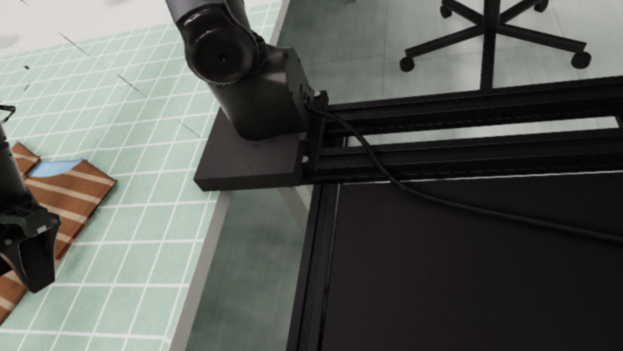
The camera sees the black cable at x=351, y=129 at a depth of 432mm.
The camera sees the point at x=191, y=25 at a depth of 326mm.
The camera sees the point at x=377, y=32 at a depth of 1815mm.
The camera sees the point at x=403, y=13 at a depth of 1847mm.
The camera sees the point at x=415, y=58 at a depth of 1639mm.
